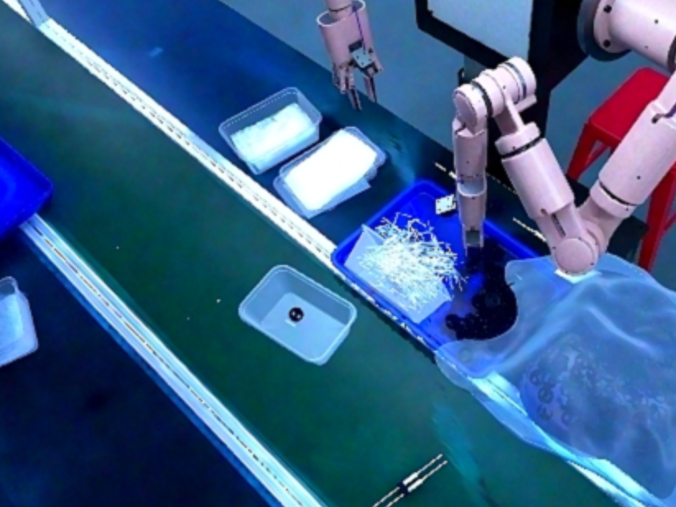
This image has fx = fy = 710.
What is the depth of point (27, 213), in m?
1.415
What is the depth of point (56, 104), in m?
1.623
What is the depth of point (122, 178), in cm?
149.1
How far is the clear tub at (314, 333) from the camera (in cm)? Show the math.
Physical size ~ 18.2 cm
Edge pixels: (256, 286), (341, 340)
Size in the image = sqrt((341 - 256)**2 + (340 - 286)**2) = 101 px
Distance from the camera = focal length * physical size / size in the image = 710 * 18.2 / 101 = 127.9 cm
